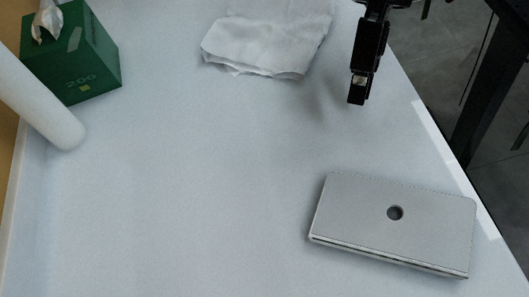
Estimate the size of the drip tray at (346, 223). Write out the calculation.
Physical span ≈ 18.1 cm
Edge pixels: (318, 202), (472, 240)
Apparent span = √((472 - 318)² + (240 - 202)²) = 159 px
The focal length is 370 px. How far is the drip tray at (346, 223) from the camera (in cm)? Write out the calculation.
Distance from the camera = focal length · physical span / apparent span = 370 · 18.1 / 159 = 42.1 cm
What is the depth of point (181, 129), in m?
0.601
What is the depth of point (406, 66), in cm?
168.8
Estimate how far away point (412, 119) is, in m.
0.535
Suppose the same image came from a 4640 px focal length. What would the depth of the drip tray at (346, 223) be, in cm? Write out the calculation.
Distance from the camera = focal length · physical span / apparent span = 4640 · 18.1 / 159 = 528.2 cm
